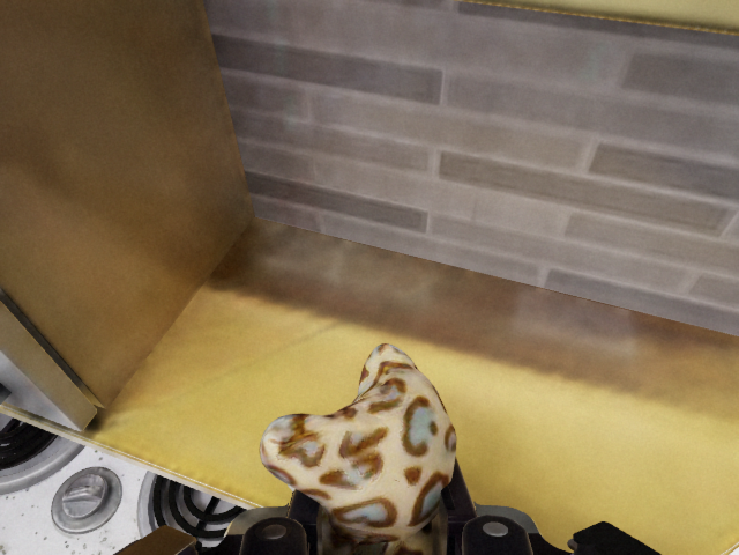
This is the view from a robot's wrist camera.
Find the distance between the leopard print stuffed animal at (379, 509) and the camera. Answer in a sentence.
The leopard print stuffed animal at (379, 509) appears at a camera distance of 10.4 centimetres.
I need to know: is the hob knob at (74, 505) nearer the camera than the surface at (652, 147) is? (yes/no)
No.
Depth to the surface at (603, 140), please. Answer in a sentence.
The range from the camera to the surface at (603, 140) is 17.9 centimetres.
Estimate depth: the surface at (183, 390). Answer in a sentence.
In this image, the depth of the surface at (183, 390) is roughly 20.4 centimetres.
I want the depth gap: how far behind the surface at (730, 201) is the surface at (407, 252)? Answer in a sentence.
The front-to-back separation from the surface at (730, 201) back to the surface at (407, 252) is 7.5 centimetres.
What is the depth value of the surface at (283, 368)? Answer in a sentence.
The surface at (283, 368) lies at roughly 21.1 centimetres from the camera.
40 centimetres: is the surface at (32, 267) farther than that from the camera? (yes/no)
No.
